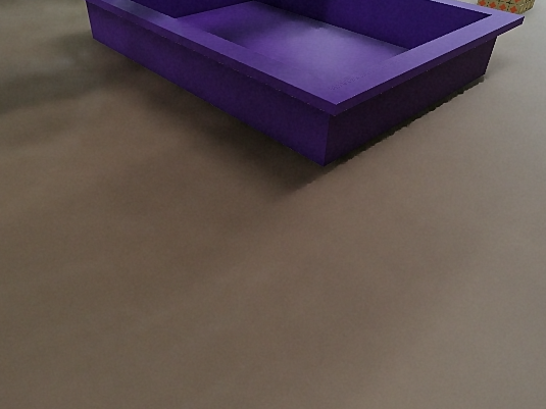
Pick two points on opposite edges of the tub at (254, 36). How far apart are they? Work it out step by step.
Real span ≈ 38.4 cm
Edge pixels: (87, 14), (445, 96)
Apparent span = sqrt((445 - 87)^2 + (96 - 14)^2) = 367 px
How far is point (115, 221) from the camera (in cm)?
27.7
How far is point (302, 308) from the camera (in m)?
0.23
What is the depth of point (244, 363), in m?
0.20
